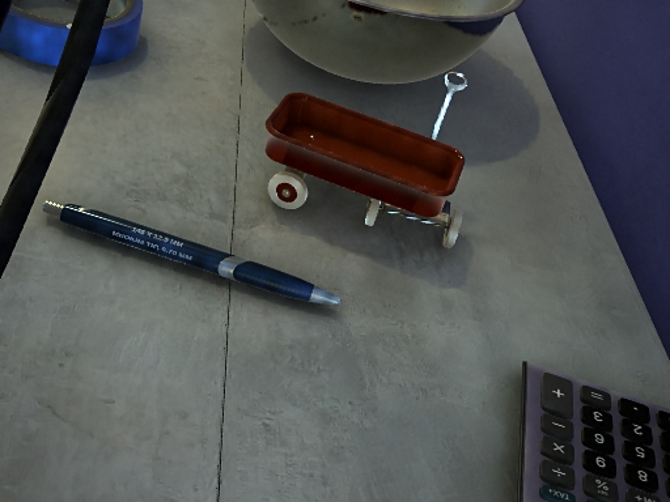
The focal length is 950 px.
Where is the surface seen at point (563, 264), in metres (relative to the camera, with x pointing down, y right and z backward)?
(0.007, 0.124, -0.518)

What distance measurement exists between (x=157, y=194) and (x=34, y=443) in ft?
0.548

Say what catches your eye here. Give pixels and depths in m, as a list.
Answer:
- red toy wagon (360,147): 0.512 m
- dark blue pen (258,273): 0.435 m

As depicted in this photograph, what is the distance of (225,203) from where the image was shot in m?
0.488

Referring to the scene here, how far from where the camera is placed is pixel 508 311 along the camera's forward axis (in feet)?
1.557

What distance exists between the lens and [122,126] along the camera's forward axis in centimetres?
52.0

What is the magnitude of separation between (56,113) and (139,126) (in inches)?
15.19

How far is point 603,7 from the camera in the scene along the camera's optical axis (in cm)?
64.4

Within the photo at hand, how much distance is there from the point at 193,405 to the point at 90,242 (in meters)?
0.106

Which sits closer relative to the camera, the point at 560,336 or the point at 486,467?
the point at 486,467

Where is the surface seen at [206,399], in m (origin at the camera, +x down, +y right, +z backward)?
(0.060, -0.052, -0.383)

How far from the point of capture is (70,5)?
0.611 metres

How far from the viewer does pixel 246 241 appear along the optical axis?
0.468 m

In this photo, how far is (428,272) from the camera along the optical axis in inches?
19.04

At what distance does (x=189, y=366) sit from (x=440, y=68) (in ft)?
0.945

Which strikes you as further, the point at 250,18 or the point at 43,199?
the point at 250,18

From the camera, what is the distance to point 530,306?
482mm
